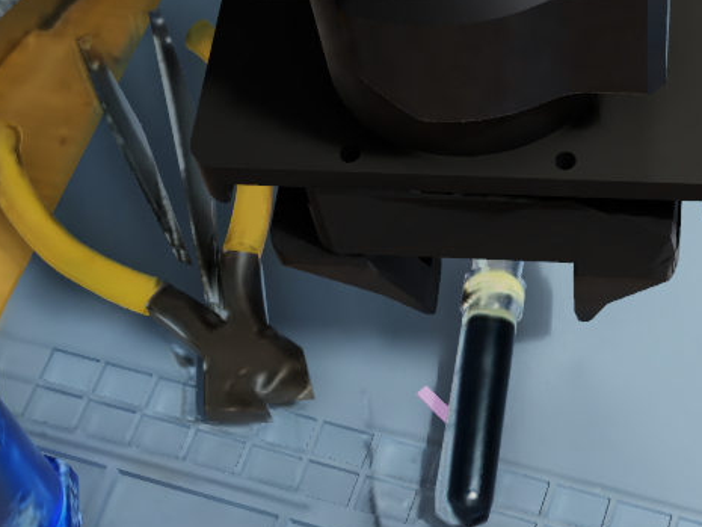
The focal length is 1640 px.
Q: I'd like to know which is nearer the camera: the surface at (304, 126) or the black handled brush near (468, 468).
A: the surface at (304, 126)
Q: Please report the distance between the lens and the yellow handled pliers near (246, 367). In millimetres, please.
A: 418 mm
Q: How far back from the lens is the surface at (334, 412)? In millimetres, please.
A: 415 mm
